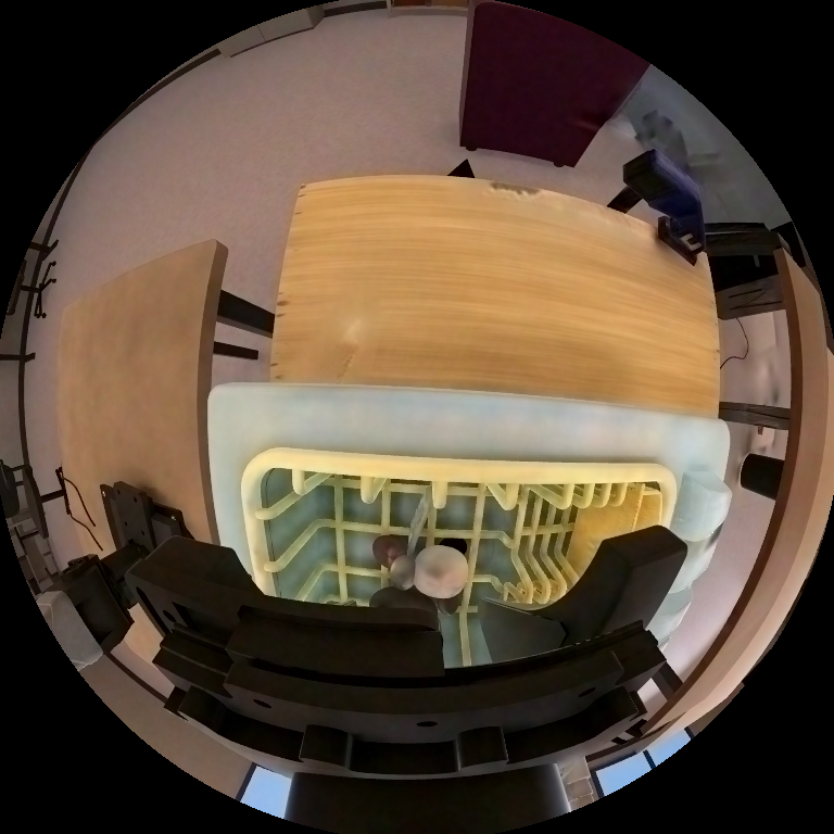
Give the depth of the point at (451, 556) relative to the camera. Measure in centimetres. Reply in plain English.
=> Roughly 13.3 centimeters.
Estimate how much forward motion is left before the fingertips draw level with the point at (110, 489). Measure in centimetres. Reply in plain English.
=> 10.1 centimeters forward.
how much to move the arm left or right and up or down so it lines up with the point at (165, 285)
Measure in centimetres. Reply in plain English.
=> 26.7 centimeters to the left and 22.1 centimeters up should do it.
Is the point at (165, 285) still farther away than 30 centimeters along the line the tool tip is pointing? (Y/N)
=> N.
What is the lateral distance, with direction, from the gripper tips to the point at (110, 489)? Measure in centimetres. Reply in plain English.
=> 41.0 centimeters to the left to line up with the point at (110, 489).
In the wrist view, how should the gripper be shifted to sit in line with the point at (451, 556)? Measure in centimetres. Reply in plain English.
=> The move is 1.7 centimeters to the right and 3.1 centimeters up.
